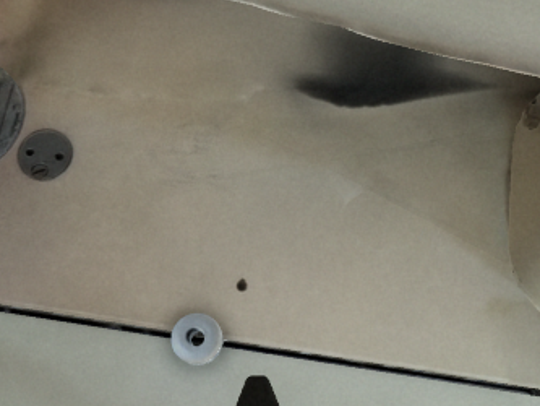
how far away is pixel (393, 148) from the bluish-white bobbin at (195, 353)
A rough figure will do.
The distance separating the bluish-white bobbin at (195, 353) and pixel (393, 148) is roughly 13 centimeters.

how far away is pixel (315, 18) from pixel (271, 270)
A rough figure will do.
The distance separating pixel (271, 270) and pixel (315, 18) is roughly 15 centimeters.

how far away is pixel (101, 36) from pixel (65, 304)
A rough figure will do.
The distance separating pixel (65, 304) and pixel (101, 36) is roughly 13 centimeters.

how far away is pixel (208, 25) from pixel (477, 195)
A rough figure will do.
The distance separating pixel (477, 195) and pixel (208, 25) is roughly 15 centimeters.

